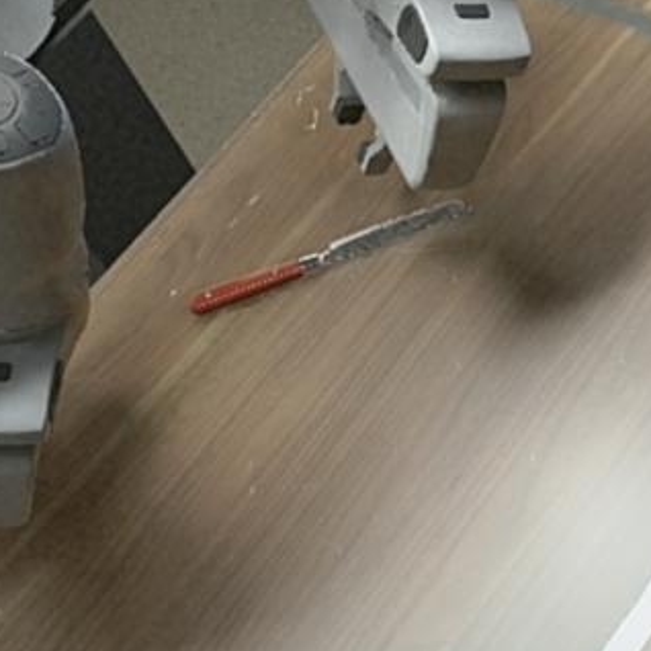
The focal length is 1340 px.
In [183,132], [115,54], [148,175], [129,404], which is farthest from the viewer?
[183,132]

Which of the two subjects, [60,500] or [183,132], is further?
[183,132]

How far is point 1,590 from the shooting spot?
0.900m

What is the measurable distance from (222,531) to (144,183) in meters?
0.554

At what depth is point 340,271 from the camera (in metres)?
0.946

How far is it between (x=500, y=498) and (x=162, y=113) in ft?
5.361

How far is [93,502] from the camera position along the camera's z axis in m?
0.913

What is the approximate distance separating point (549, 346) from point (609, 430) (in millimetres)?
70

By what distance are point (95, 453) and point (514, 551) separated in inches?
11.89

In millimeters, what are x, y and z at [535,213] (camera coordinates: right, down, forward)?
(143, -76, 920)

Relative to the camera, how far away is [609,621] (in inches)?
30.24

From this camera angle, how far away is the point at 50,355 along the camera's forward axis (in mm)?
691

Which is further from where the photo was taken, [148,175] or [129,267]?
[148,175]

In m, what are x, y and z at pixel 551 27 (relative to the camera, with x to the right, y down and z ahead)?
(0.169, -0.223, 0.999)

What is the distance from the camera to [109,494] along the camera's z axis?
2.991 ft

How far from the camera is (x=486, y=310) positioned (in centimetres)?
89.3

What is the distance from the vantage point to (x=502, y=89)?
75.6 cm
